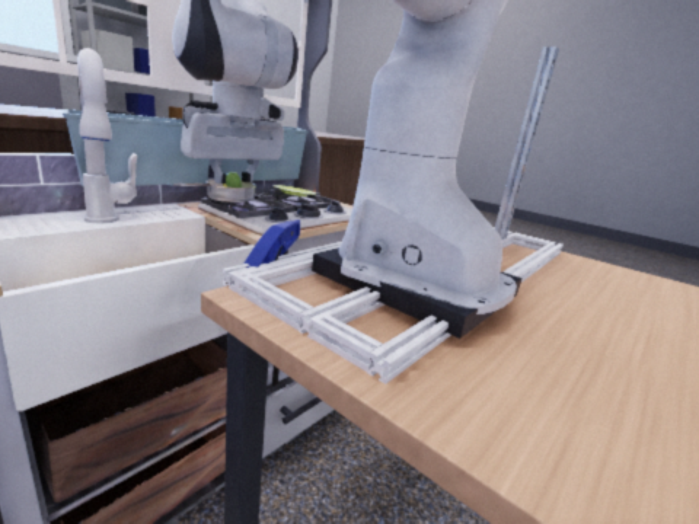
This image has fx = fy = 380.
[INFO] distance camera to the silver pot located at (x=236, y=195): 69.0 cm
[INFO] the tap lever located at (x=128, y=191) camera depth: 60.7 cm
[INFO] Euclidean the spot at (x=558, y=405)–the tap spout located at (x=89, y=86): 60.0 cm
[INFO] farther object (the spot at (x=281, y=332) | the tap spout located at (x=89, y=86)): the tap spout located at (x=89, y=86)
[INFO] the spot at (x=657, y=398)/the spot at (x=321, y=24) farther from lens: the spot at (x=321, y=24)
